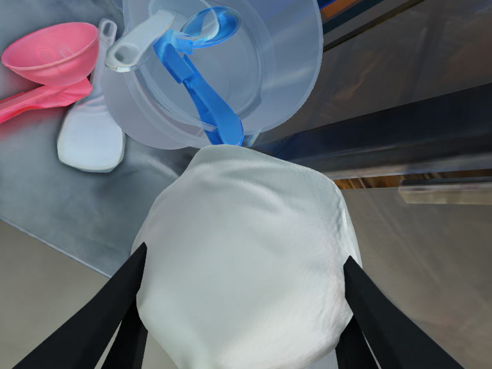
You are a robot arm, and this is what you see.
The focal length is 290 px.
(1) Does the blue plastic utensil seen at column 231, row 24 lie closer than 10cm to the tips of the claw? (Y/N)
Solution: N
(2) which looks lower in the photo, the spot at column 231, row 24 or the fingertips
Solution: the fingertips
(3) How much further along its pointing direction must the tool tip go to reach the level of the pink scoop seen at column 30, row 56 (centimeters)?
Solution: 27.0cm
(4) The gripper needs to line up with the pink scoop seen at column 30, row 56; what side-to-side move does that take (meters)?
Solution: 0.243m to the left
